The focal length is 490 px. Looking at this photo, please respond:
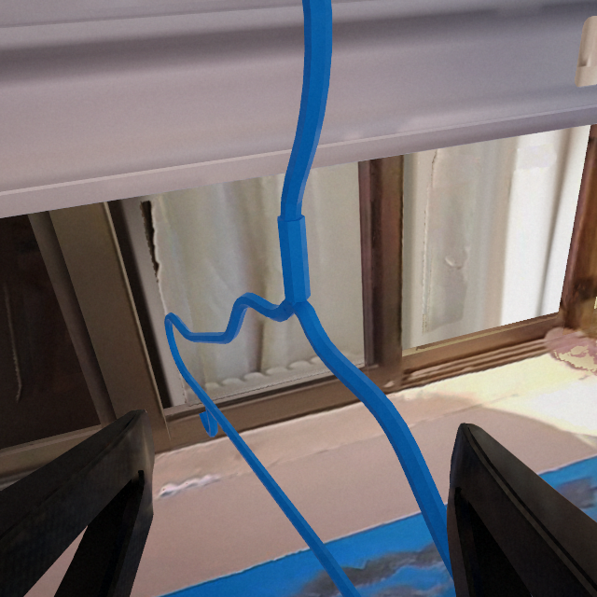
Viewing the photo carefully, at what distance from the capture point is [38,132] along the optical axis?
11.6 centimetres

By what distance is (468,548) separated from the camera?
0.090 metres

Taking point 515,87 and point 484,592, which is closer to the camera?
point 484,592

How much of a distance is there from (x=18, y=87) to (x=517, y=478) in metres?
0.129

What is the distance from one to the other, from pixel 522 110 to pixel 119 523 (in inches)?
6.24

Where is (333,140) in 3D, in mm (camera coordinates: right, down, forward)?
(10, -45, 139)

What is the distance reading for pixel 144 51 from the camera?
11.6 cm

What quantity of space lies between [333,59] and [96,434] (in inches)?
4.26

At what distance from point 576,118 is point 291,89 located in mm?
96

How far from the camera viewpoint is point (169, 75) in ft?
0.393

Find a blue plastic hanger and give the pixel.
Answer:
(311,90)

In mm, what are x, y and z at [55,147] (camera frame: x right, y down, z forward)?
(-59, -37, 119)

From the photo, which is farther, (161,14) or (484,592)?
(161,14)

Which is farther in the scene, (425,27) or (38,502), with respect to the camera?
(425,27)

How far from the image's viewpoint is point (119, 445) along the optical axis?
85mm

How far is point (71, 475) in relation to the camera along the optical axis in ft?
0.239

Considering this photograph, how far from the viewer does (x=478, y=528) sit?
0.291ft

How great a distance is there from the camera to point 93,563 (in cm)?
8.6
